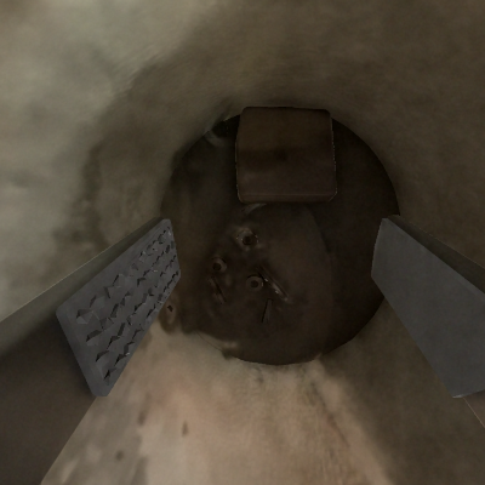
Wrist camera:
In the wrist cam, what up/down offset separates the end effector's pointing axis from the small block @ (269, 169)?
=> 1.9cm up
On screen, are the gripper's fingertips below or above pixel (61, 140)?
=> below
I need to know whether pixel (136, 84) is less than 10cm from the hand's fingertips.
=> yes
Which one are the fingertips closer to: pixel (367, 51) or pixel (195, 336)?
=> pixel (367, 51)
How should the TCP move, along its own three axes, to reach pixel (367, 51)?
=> 2.8cm to the right, 6.3cm up and 1.1cm forward
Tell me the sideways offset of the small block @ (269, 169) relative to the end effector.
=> 0.3cm to the left
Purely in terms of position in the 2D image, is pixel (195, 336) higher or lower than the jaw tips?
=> lower
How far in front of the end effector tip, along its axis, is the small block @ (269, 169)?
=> 7.1cm
